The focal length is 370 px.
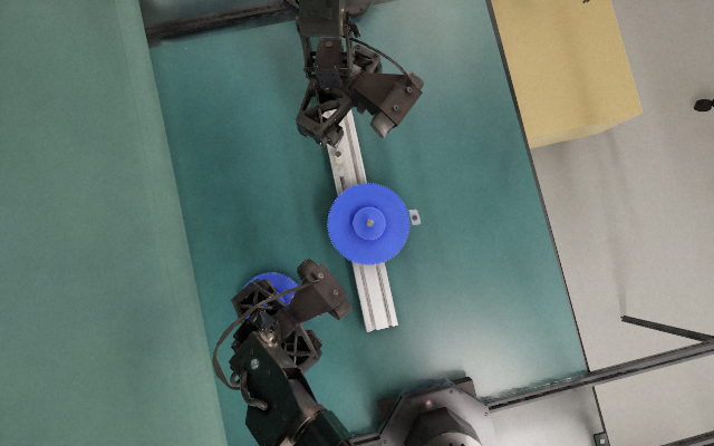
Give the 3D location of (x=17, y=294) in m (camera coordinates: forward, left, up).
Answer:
(0.352, 0.321, -0.068)

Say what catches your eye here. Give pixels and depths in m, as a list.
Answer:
- large blue gear [392, 215]: 0.687 m
- silver aluminium rail [376, 278]: 0.698 m

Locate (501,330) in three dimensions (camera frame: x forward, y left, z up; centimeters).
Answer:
(73.2, -28.4, -21.1)

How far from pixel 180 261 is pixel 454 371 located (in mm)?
554

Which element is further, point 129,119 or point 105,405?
point 129,119

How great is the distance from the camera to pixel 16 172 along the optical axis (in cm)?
38.3

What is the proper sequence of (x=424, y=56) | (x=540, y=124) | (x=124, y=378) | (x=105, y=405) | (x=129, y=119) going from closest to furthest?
(x=105, y=405) → (x=124, y=378) → (x=129, y=119) → (x=424, y=56) → (x=540, y=124)

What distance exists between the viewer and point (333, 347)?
71.5 centimetres

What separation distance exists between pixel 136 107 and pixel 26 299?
0.413 metres

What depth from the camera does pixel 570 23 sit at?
4.338ft

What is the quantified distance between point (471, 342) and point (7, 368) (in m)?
0.673

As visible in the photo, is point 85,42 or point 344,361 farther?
point 344,361

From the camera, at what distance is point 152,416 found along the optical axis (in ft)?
1.697

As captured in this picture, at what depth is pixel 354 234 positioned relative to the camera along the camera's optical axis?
2.235 feet

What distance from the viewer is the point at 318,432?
1.175 ft

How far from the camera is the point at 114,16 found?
65.9cm

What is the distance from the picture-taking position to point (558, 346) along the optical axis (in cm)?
73.5

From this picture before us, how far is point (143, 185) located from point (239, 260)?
0.690 feet
